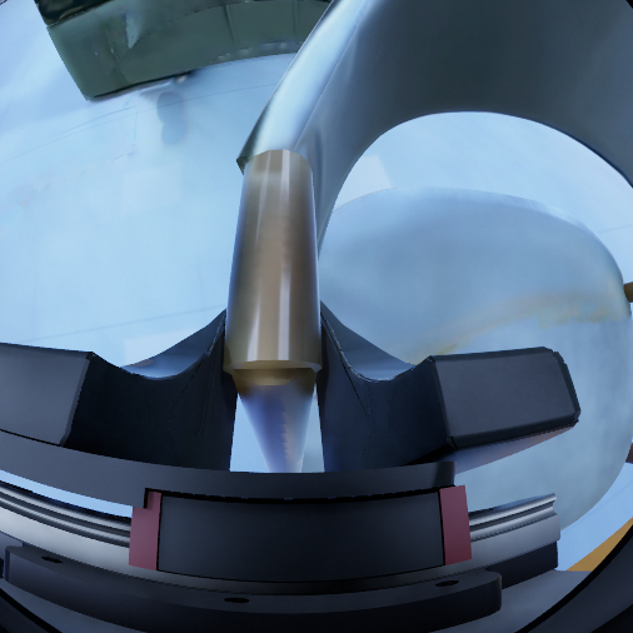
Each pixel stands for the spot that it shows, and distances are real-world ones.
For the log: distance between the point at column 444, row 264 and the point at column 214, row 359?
30.4 cm.
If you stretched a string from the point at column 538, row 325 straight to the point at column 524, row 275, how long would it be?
5.7 cm.
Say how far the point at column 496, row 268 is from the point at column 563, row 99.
20.5 cm.
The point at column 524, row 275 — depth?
34.2 cm.
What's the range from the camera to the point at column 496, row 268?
34.5 cm.
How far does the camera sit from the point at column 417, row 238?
35.3 cm.
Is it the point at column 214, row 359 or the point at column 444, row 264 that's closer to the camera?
The point at column 214, row 359.
